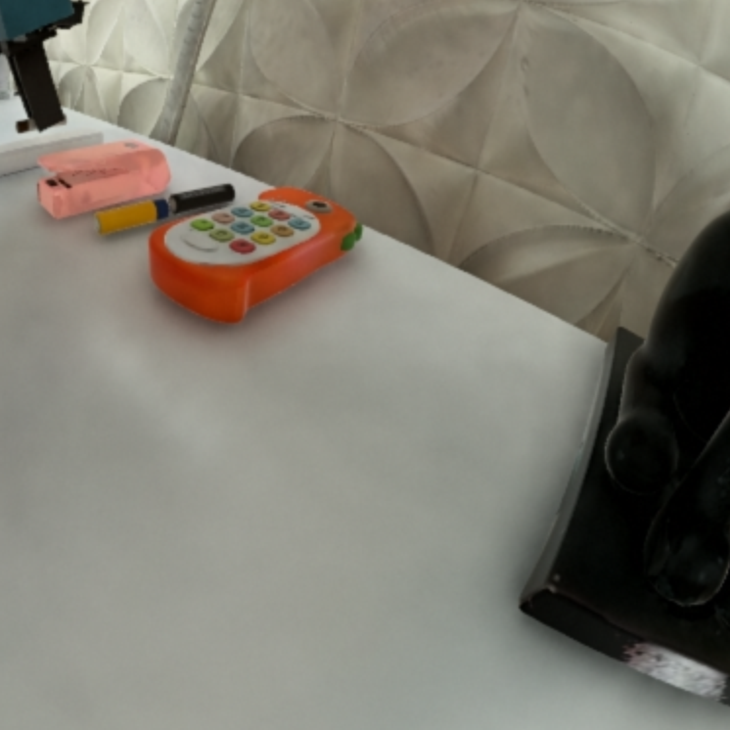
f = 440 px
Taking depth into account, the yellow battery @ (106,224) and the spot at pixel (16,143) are 19.5 cm apart.
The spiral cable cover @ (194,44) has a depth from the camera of 33.7 cm.
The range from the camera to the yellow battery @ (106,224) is 21.6 cm.
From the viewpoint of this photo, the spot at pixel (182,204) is 25.5 cm away.
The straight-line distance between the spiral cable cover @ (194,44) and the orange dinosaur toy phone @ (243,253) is 32.9 cm.
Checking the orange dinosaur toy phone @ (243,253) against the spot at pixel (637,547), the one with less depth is the spot at pixel (637,547).
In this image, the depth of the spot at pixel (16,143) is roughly 26.5 cm.
